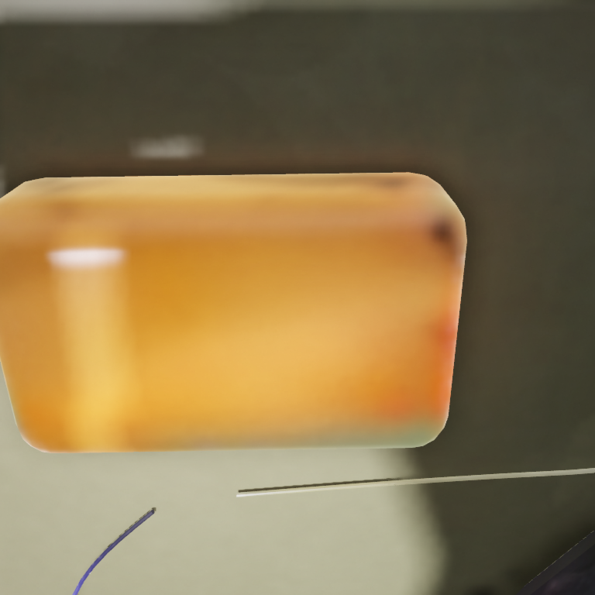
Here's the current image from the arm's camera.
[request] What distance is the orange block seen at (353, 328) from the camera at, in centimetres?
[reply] about 8.5 cm
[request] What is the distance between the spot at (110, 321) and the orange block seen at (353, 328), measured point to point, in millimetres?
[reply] about 32 mm
